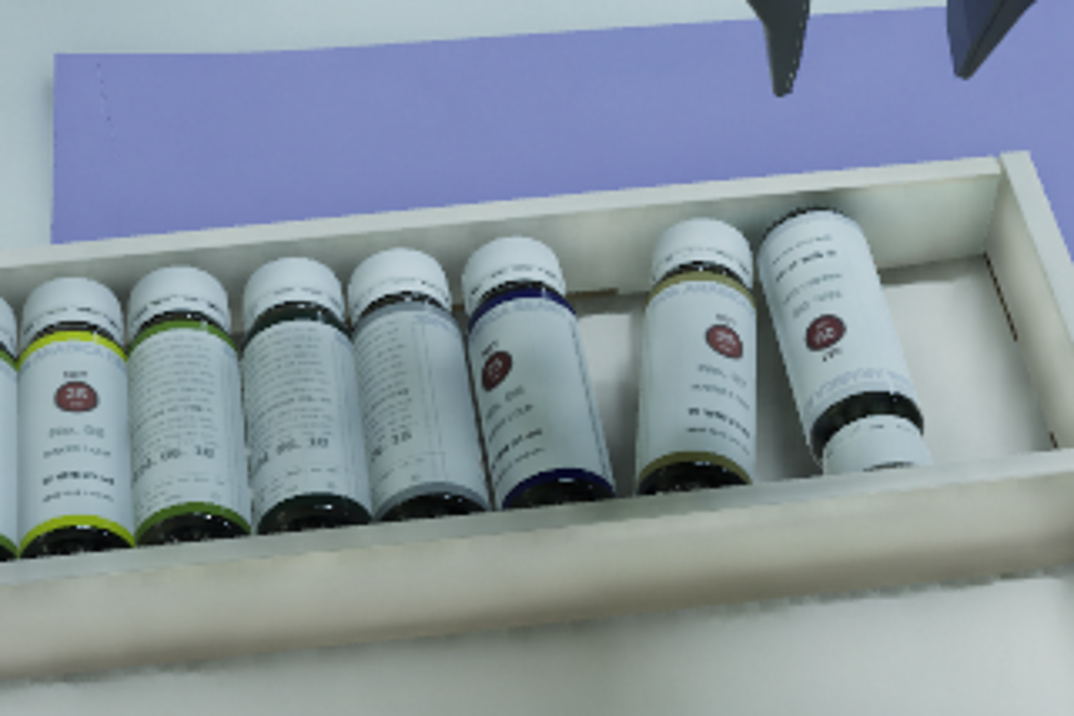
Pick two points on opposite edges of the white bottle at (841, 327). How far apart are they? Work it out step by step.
Actual size ≈ 2.4 cm
Edges: (779, 346), (889, 313)
Apparent size = √((889 - 779)² + (346 - 313)²) = 115 px
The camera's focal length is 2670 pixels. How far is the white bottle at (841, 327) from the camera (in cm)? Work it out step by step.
Distance from the camera = focal length · actual size / apparent size = 2670 · 2.4 / 115 = 55.7 cm
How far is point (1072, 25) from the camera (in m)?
0.660
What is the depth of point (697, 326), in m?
0.557
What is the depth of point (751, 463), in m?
0.541
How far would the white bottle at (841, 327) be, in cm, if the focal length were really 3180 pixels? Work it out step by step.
Distance from the camera = focal length · actual size / apparent size = 3180 · 2.4 / 115 = 66.4 cm
